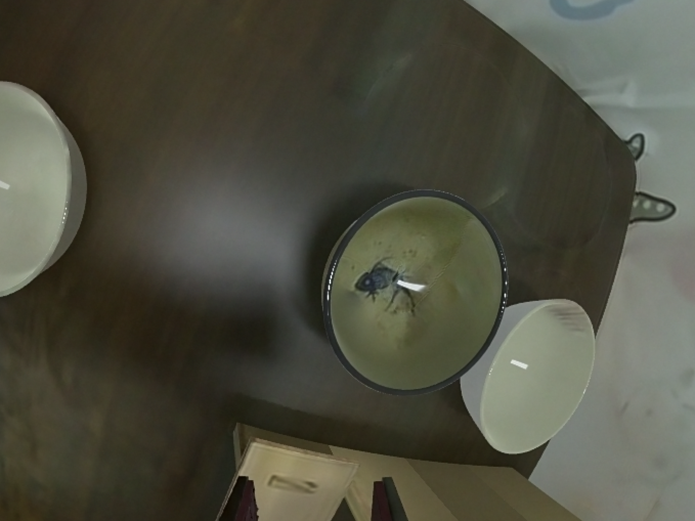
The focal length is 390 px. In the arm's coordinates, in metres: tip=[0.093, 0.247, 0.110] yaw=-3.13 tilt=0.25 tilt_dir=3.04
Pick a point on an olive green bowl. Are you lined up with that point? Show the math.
Olive green bowl: pixel (381, 294)
Spot straight below the gripper: (270, 376)
Offset right in the image ≈ 0.071 m
Offset up in the image ≈ 0.052 m
Image right, in the arm's axes = (cos(yaw), sin(yaw)) = (cos(-3.13), sin(-3.13)) = (-1.000, -0.012)
Image up, in the arm's axes = (-sin(yaw), cos(yaw)) = (0.012, -1.000)
Move = offset right * image right + offset up * image up = 0.071 * (-1.000, -0.012) + 0.052 * (0.012, -1.000) = (-0.070, -0.053) m
New position = tip + move = (0.093, 0.247) + (-0.070, -0.053) = (0.023, 0.194) m
Distance to move = sqrt((-0.070)^2 + (-0.053)^2) = 0.088 m
Lined up (within 0.02 m)? 0.088 >= 0.02, so no
